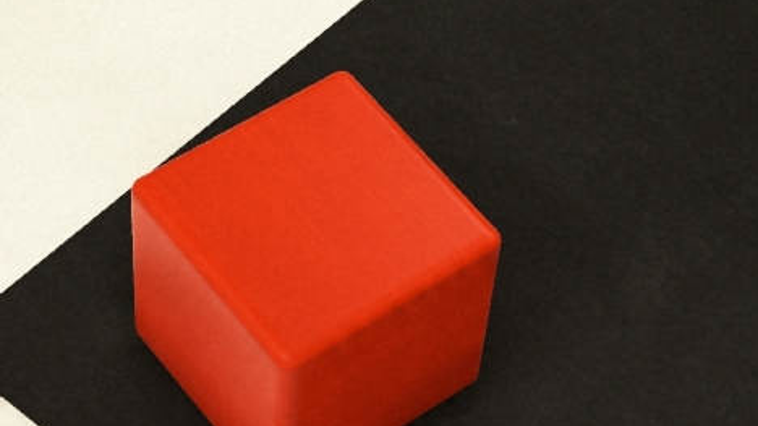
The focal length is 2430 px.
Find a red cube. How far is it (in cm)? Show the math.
Position in the image: (381, 282)
Edges: (223, 132), (406, 424)
Size in pixels = √((406 - 223)² + (424 - 132)²) = 345 px
True size ≈ 6.6 cm
Distance from the camera = focal length × true size / size in pixels = 2430 × 6.6 / 345 = 46.5 cm
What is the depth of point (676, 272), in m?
0.497
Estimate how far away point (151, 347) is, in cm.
46.8
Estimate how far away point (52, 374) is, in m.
0.467
